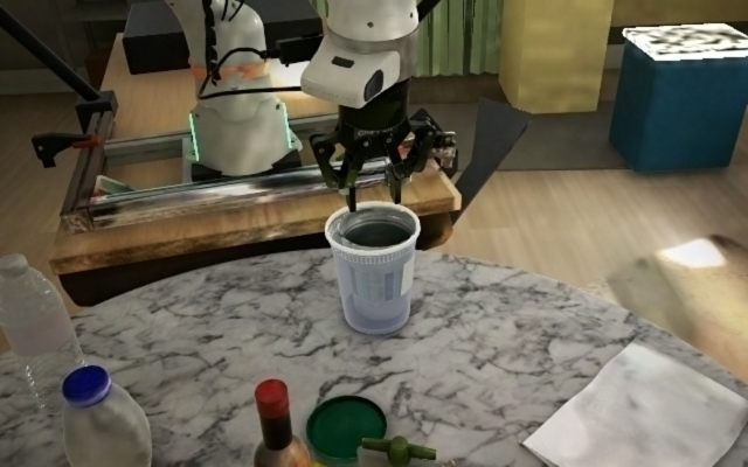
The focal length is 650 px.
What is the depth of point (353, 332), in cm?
83.5
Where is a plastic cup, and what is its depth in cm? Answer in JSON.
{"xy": [362, 277], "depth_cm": 77.1}
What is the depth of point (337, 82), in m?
0.585
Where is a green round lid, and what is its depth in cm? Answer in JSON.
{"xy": [348, 418], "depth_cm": 71.0}
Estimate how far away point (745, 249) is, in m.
2.220
